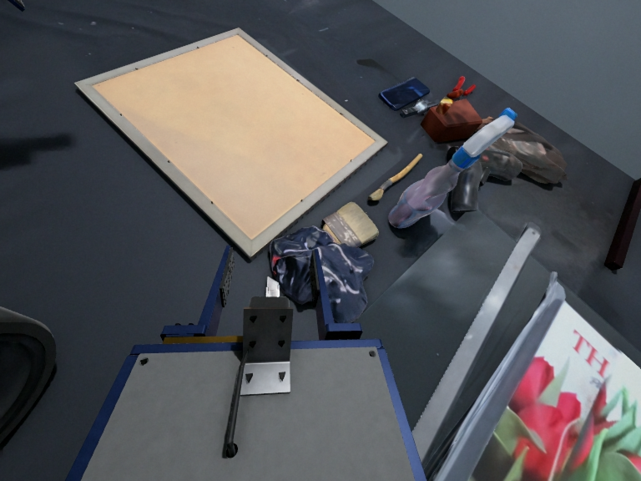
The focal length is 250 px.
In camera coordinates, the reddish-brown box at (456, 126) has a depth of 55.9 cm.
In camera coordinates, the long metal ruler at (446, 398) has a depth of 35.3 cm.
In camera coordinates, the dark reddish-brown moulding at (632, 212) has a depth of 57.3 cm.
